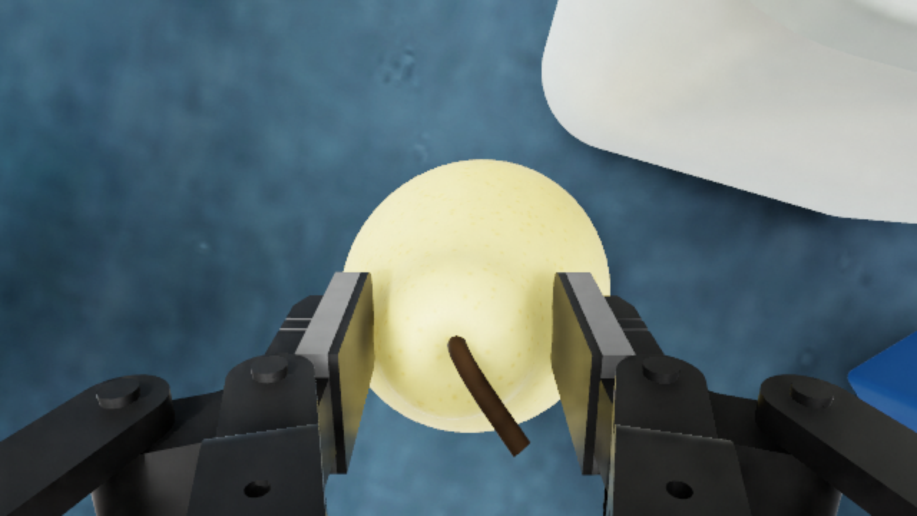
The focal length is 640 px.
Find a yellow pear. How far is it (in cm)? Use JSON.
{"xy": [446, 303], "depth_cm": 11.7}
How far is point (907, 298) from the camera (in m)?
0.222
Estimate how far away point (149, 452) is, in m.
0.081
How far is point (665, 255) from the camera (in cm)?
22.2
